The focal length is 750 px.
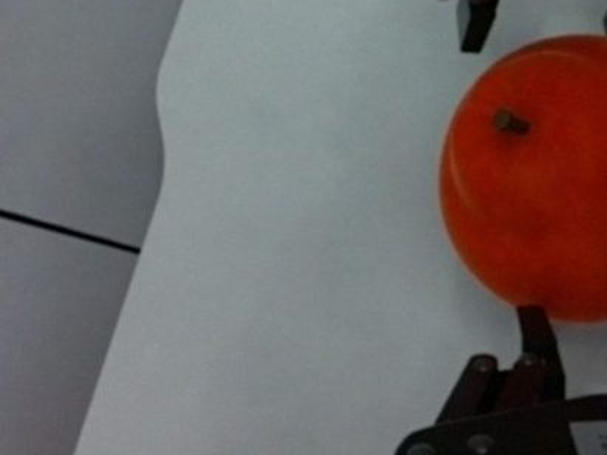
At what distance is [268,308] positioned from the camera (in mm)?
296

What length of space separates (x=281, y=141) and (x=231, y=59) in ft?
0.17

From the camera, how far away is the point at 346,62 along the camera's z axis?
30.4cm

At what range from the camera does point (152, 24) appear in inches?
13.65

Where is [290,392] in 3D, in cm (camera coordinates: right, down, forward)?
(-0.2, 5.7, 28.3)

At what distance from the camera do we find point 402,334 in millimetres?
267

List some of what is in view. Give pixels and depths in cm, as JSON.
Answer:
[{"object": "red orange round fruit", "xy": [600, 148], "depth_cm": 16.9}]

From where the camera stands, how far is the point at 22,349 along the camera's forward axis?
1.077 ft

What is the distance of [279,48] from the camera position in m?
0.32

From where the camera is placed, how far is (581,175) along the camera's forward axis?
0.17m

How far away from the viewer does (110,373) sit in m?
0.32

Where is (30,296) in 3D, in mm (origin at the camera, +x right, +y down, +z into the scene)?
(-104, 24, 325)

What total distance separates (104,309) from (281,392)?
111 millimetres
